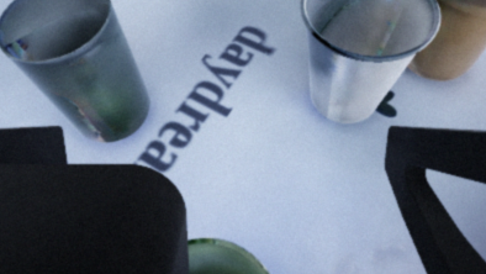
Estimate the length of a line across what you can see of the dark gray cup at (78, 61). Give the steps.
Physical size ≈ 6.7 cm
Opposite edges: (44, 94), (120, 23)
Size in pixels = √((120 − 44)² + (94 − 23)²) = 104 px
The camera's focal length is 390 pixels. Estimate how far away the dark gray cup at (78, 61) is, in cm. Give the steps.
Depth = focal length × physical size ÷ size in pixels = 390 × 6.7 ÷ 104 = 25.1 cm
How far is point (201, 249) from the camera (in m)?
0.200
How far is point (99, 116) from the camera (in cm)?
27.6
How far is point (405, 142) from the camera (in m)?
0.108
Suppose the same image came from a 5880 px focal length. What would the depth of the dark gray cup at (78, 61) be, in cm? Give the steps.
Depth = focal length × physical size ÷ size in pixels = 5880 × 6.7 ÷ 104 = 378.8 cm
